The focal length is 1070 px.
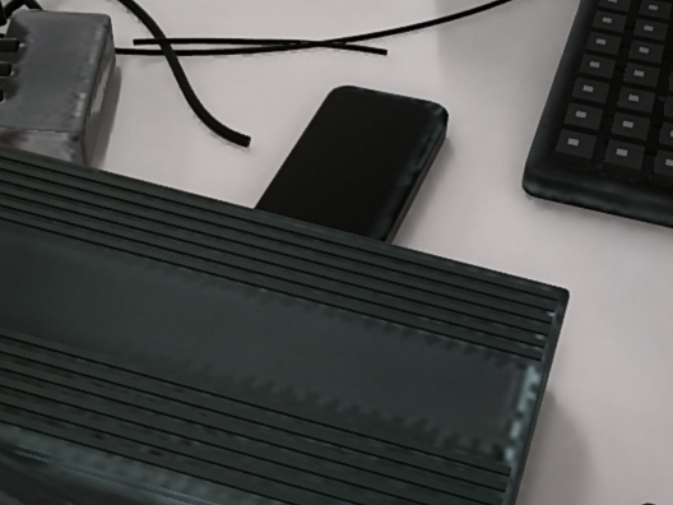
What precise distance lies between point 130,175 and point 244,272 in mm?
131

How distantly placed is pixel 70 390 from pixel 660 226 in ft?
0.86

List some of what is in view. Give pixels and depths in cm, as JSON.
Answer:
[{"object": "black keyboard", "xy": [663, 107], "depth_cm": 49.0}]

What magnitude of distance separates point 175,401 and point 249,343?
3.0cm

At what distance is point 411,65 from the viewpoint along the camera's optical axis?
0.53 metres

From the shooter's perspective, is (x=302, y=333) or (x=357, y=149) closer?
(x=302, y=333)

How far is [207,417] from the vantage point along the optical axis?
30.7 centimetres

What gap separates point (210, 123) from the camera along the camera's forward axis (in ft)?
1.58

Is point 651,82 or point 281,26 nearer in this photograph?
point 651,82

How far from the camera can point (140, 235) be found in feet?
1.18

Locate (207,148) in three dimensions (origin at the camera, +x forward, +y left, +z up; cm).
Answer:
(47.8, 5.7, 4.6)

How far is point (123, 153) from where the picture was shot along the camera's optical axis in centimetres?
47.3

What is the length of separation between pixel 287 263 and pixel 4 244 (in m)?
0.09

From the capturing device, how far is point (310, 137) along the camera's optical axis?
46.3 centimetres

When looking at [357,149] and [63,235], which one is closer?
[63,235]

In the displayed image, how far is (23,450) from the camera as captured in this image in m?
0.30

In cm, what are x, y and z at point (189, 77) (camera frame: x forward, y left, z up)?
(51.7, 7.0, 8.4)

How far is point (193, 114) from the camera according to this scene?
496 mm
